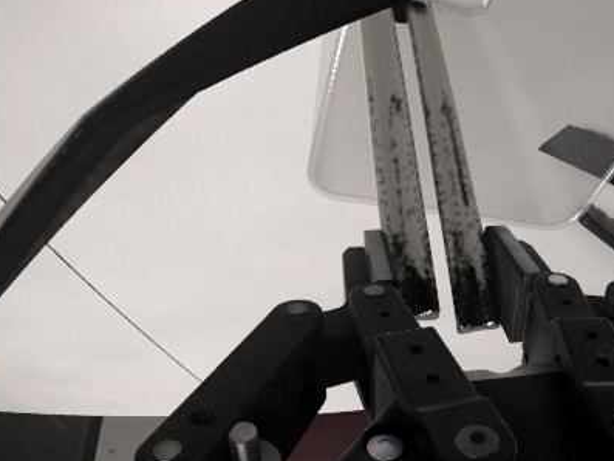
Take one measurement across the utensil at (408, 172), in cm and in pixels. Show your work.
True size ~ 3.2 cm
Edge pixels: (374, 180), (466, 160)
Apparent size = sqrt((466 - 374)**2 + (180 - 160)**2) = 94 px
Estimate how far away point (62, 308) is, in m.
0.58
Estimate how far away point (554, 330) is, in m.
0.10
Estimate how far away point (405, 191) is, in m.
0.17
